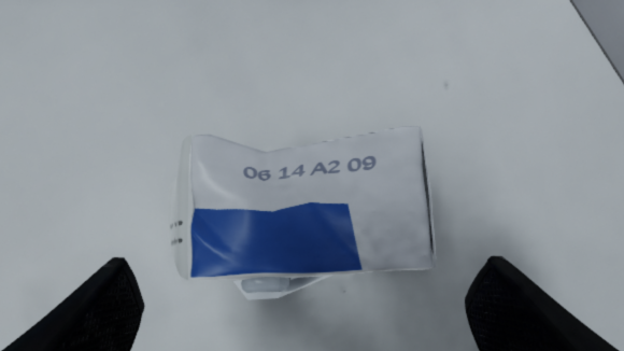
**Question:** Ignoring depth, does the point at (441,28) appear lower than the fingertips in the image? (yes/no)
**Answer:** No.

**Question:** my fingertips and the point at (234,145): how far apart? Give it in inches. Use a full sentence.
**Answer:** The separation between the fingertips and the point at (234,145) measures 1.7 inches.

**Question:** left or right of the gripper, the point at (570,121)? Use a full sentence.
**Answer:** In this image, the point at (570,121) sits on the gripper's right.

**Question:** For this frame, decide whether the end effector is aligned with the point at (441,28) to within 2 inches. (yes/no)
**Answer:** no

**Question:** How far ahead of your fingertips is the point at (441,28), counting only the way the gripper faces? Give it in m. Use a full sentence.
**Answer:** Projected onto the approach axis, the distance from the fingertips to the point at (441,28) comes to 0.154 meters.

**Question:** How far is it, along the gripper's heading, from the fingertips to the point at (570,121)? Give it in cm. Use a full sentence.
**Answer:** The axial distance from the jaws to the point at (570,121) is 11.9 centimeters.

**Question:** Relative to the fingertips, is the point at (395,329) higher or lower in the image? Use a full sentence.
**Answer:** In the image, the point at (395,329) appears lower than the fingertips.

